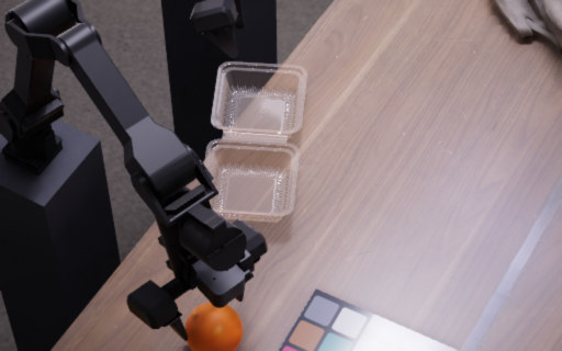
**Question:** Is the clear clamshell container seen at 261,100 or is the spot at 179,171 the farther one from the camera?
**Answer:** the clear clamshell container seen at 261,100

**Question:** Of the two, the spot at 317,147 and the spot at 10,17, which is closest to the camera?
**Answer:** the spot at 10,17

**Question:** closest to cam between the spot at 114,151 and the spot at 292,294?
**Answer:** the spot at 292,294

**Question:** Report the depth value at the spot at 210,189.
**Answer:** roughly 1.84 meters

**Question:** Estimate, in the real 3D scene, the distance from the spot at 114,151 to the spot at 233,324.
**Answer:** roughly 1.42 meters

